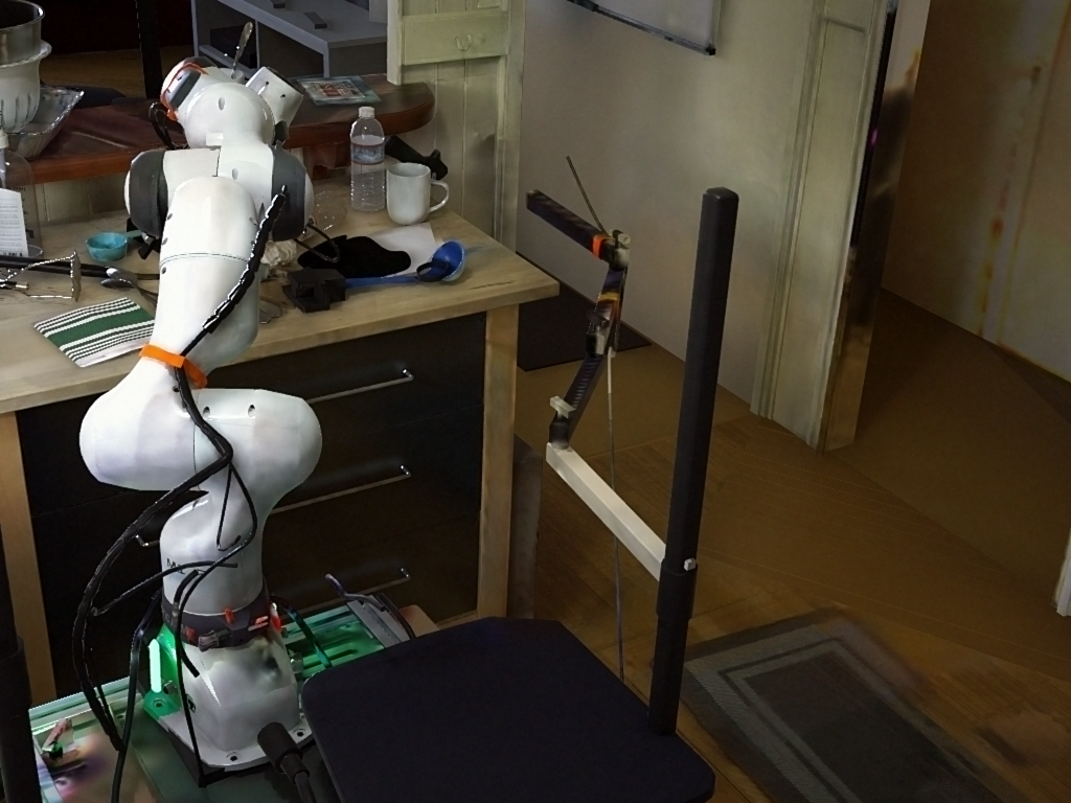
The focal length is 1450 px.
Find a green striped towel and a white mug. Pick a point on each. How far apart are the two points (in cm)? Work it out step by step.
Green striped towel: pixel (99, 336), depth: about 222.5 cm
White mug: pixel (415, 183), depth: about 268.1 cm
Gap across the image: about 54.2 cm
Depth gap = 268.1 - 222.5 = 45.6 cm
Distance = sqrt(gap across the image^2 + depth gap^2) = sqrt(54.2^2 + 45.6^2) = 70.8 cm
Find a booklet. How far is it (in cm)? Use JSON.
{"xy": [343, 87], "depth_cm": 294.6}
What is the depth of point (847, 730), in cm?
286.8
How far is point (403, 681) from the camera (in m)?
1.58
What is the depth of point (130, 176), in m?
1.68
